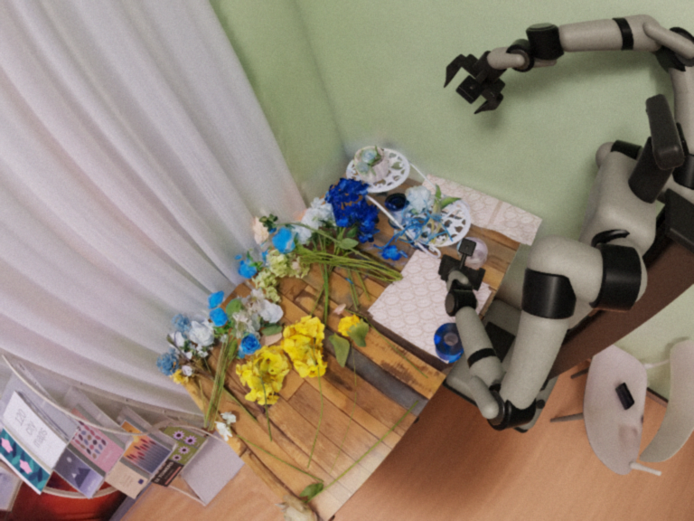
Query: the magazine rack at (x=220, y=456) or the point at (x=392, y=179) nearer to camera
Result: the point at (x=392, y=179)
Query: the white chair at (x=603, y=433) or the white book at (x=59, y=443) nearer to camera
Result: the white book
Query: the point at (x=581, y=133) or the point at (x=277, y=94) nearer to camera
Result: the point at (x=581, y=133)
